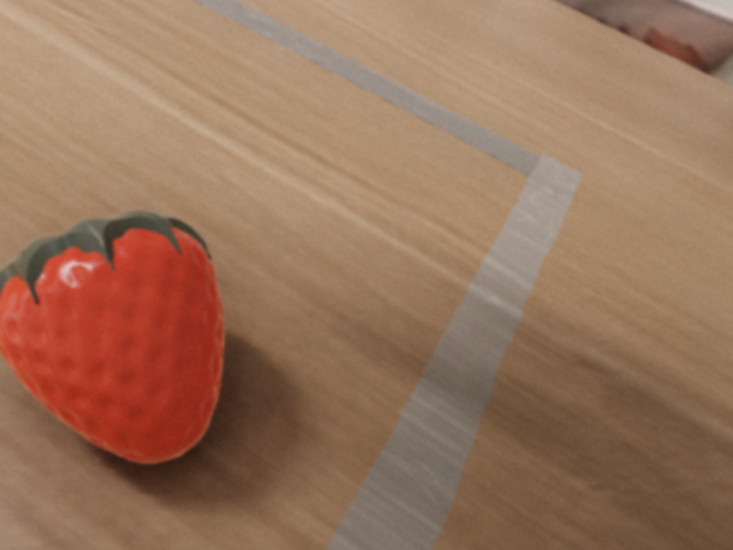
Pixel (97, 502) and pixel (374, 0): which is further from the camera?
A: pixel (374, 0)
B: pixel (97, 502)
A: pixel (374, 0)
Quick one: depth of the toy strawberry at pixel (148, 363)?
A: 4.9 centimetres
B: 9.7 centimetres
B: 9.7 centimetres
Determine the distance from pixel (2, 547) to pixel (97, 502).
1.7 centimetres
the depth at pixel (87, 482)?
A: 23.3 centimetres
B: 11.0 centimetres
C: 5.2 centimetres
B: 11.0 centimetres
